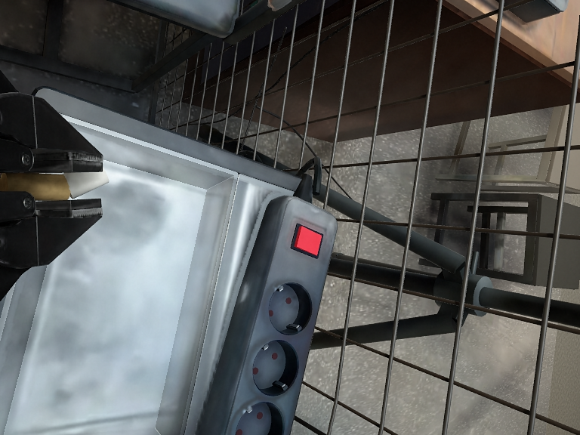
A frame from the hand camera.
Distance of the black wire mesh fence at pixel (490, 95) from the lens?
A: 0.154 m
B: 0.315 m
B

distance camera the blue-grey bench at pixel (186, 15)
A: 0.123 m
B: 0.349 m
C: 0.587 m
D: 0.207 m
C

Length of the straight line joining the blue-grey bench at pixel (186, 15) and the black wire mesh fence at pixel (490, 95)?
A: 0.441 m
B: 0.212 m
A

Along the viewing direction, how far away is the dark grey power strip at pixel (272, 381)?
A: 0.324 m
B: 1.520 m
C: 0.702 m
A

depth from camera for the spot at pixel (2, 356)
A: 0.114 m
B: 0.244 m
B

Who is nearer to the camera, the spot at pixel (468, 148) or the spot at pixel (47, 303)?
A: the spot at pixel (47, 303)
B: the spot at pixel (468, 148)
A

